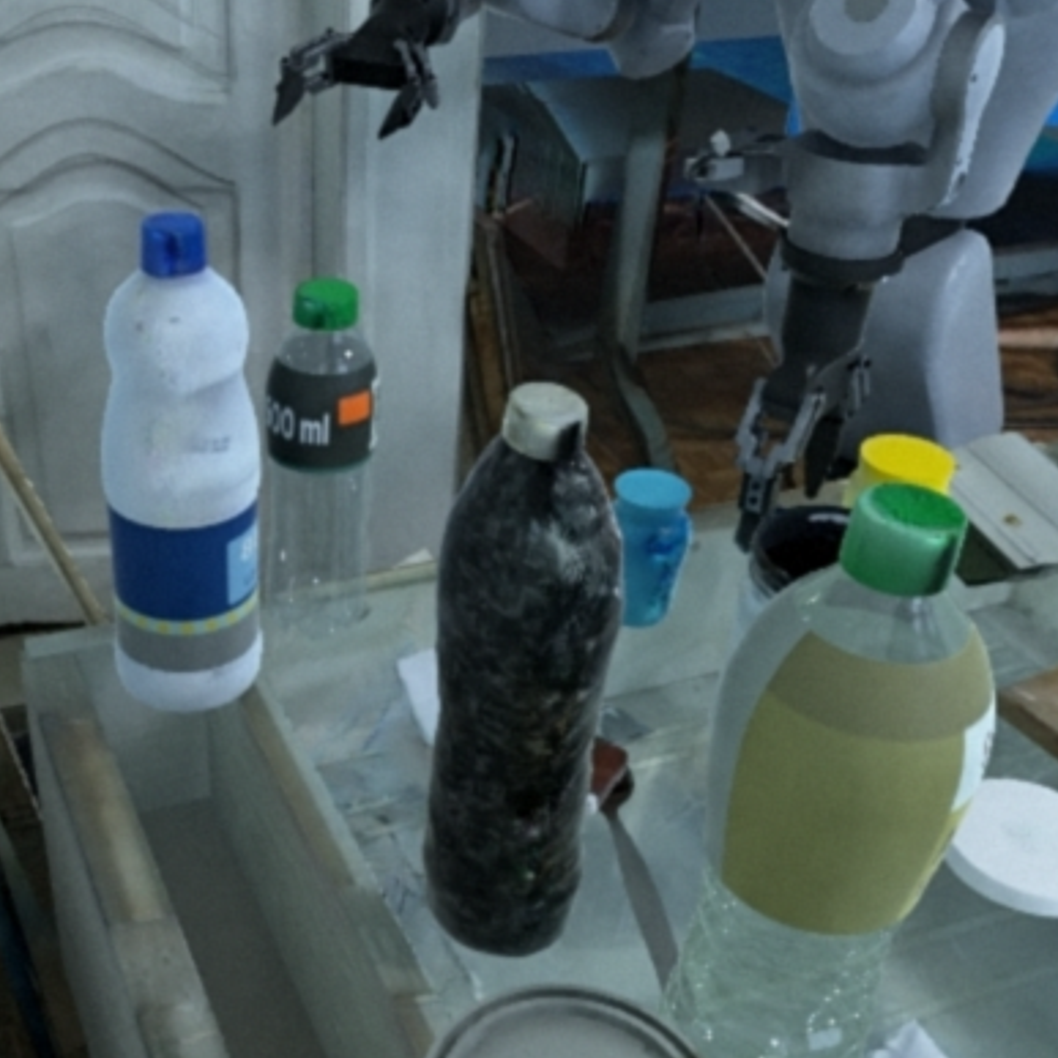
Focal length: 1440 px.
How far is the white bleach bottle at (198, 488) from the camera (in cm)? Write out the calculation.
True size ≈ 7.6 cm
Opposite edges: (104, 490), (256, 488)
Size in the image = √((256 - 104)² + (490 - 488)²) = 152 px
Depth = focal length × true size / size in the image = 1440 × 7.6 / 152 = 72.0 cm
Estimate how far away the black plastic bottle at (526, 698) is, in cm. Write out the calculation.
True size ≈ 6.7 cm
Opposite edges: (437, 686), (601, 709)
Size in the image = √((601 - 437)² + (709 - 686)²) = 166 px
Depth = focal length × true size / size in the image = 1440 × 6.7 / 166 = 58.1 cm
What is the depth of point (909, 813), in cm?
44.1
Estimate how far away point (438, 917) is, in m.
0.659
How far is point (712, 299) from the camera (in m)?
2.676
